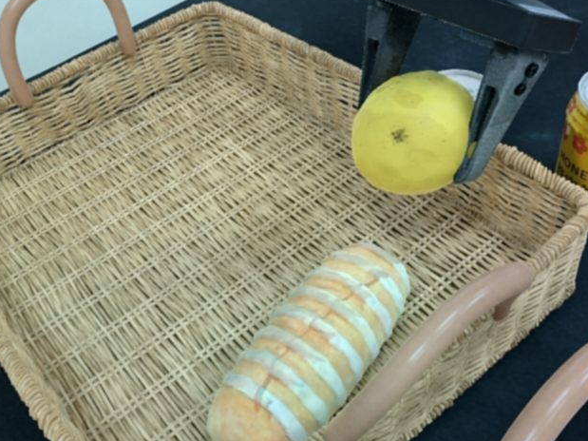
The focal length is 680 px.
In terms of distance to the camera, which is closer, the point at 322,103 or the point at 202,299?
the point at 202,299

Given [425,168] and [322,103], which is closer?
[425,168]

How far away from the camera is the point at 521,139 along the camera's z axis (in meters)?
0.50

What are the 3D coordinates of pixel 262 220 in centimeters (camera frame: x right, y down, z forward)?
(-2.1, 0.0, 46.2)

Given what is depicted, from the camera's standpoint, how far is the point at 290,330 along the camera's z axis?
342 mm

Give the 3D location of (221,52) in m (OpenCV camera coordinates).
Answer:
(-0.064, -0.149, 0.604)

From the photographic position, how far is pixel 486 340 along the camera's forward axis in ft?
1.12

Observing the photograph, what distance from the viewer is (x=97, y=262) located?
0.46 m

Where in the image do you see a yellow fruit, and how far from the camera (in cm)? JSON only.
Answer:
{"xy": [426, 124], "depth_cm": 33.1}

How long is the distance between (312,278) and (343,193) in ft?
0.38

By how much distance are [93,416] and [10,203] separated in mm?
213

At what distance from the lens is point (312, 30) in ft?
2.14

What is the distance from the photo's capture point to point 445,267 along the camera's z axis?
41.4cm

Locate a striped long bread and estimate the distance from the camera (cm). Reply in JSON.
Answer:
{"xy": [340, 316], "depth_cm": 34.4}

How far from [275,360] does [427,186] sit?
118 millimetres

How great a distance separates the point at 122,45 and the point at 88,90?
4.6 centimetres

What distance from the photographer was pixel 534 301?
1.184 ft

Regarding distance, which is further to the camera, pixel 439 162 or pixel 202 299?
pixel 202 299

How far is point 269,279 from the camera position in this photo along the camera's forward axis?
0.43m

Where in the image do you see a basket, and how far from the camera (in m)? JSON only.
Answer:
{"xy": [201, 216], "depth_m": 0.476}
